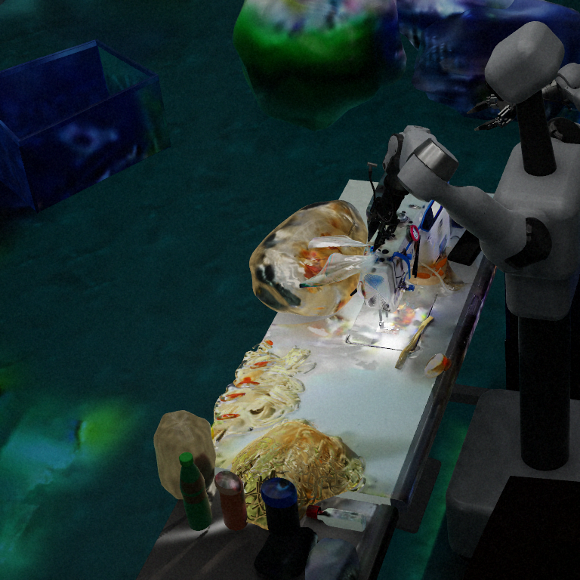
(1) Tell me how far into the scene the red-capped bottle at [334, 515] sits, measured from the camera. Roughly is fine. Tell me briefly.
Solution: 3.1 m, roughly.
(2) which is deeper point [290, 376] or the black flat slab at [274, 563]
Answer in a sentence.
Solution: That's point [290, 376].
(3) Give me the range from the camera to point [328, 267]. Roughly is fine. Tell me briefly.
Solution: Roughly 3.5 m from the viewpoint.
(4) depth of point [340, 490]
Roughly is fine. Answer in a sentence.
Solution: I'd say 3.2 m.
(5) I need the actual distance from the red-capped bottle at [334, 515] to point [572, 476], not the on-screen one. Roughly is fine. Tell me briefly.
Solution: Approximately 0.9 m.
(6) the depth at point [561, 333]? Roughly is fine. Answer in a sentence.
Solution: It's about 3.5 m away.
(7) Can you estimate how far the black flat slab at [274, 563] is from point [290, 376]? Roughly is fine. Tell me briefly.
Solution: roughly 0.6 m
